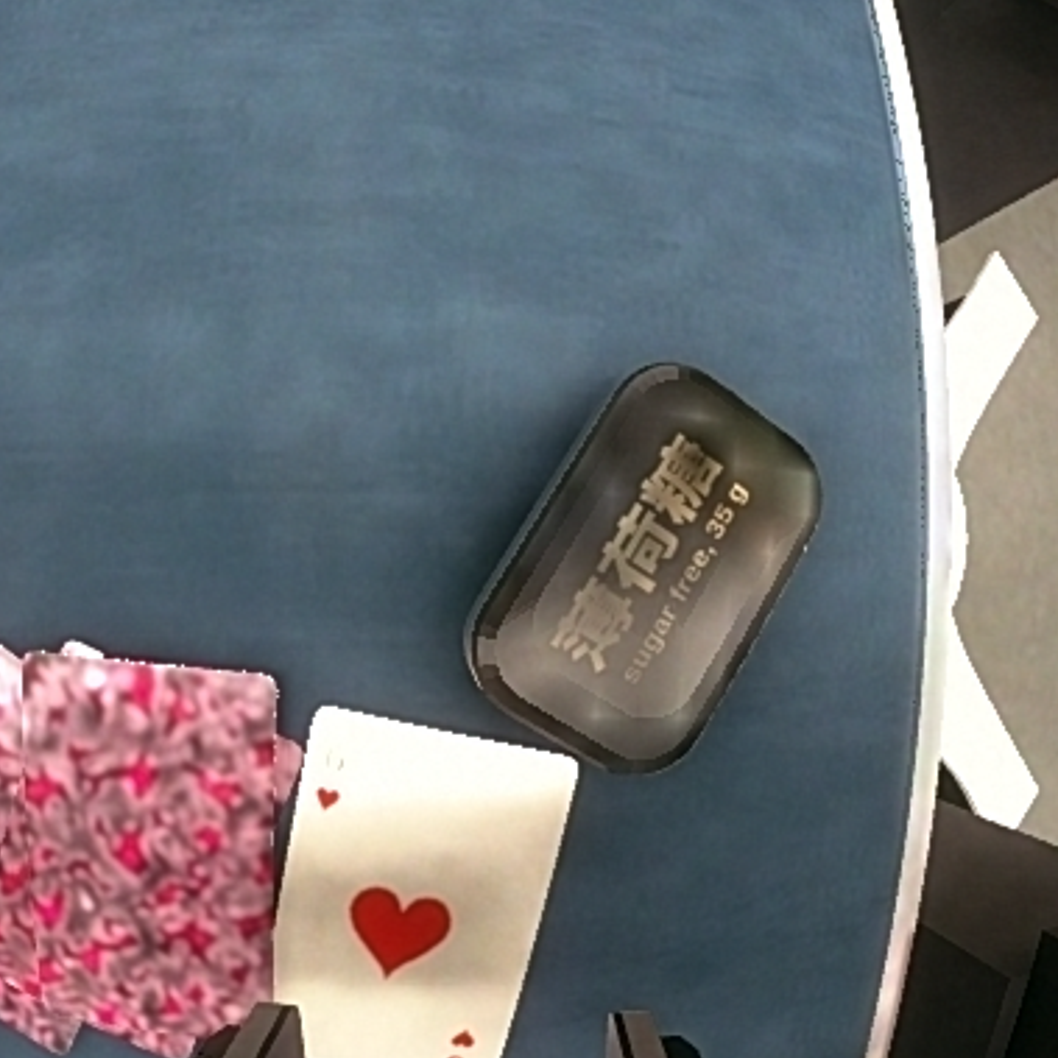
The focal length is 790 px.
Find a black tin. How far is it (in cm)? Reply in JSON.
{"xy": [646, 548], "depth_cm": 14.2}
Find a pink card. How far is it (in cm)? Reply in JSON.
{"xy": [110, 930], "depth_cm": 14.7}
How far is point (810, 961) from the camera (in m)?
0.18
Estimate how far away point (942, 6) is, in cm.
23.7
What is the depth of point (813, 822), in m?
0.17
